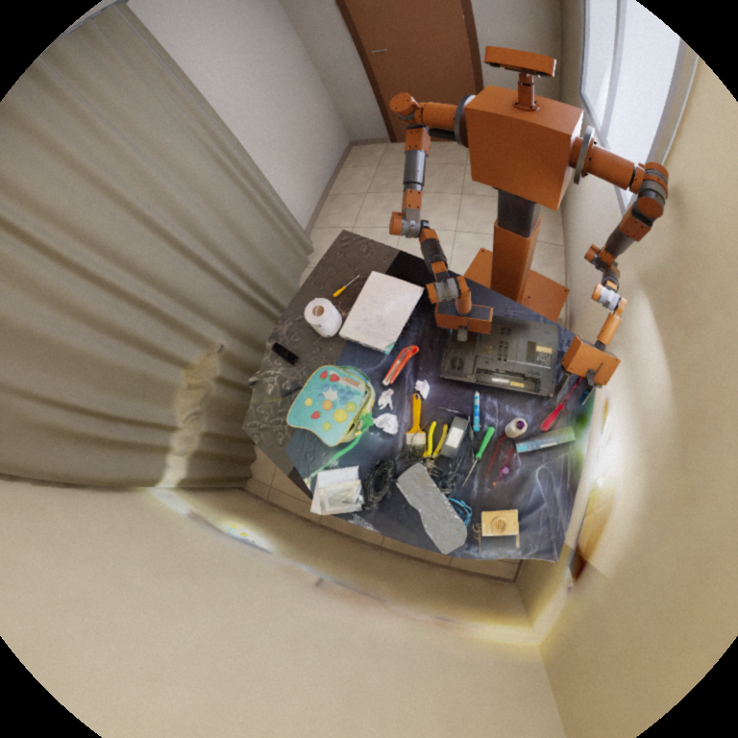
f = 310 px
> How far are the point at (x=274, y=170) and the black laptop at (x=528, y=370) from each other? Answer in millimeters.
2059 mm
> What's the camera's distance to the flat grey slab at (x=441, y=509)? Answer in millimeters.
875 mm
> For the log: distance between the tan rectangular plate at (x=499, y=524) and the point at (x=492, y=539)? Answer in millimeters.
66 mm
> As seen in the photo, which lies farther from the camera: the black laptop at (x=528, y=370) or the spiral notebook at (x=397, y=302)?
the spiral notebook
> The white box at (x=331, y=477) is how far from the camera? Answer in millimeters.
1008 mm
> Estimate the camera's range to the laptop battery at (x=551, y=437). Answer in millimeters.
833 mm
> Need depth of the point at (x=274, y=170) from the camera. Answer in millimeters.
1841 mm
